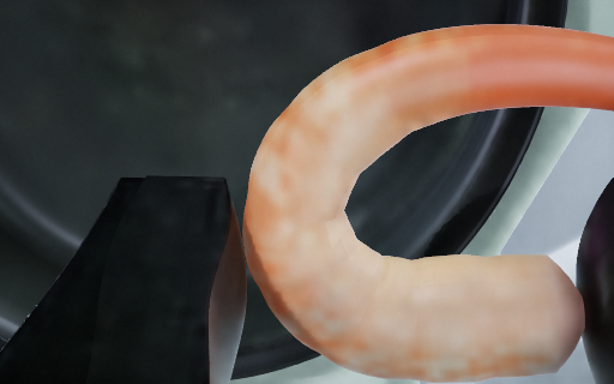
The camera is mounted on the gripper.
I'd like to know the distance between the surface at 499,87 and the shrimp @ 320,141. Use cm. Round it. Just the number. 2
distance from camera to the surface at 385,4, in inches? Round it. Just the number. 6
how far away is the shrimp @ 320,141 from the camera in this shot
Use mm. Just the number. 76
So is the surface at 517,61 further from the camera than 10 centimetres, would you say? No
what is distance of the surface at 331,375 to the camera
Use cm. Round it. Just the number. 17
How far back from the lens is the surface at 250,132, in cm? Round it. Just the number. 17
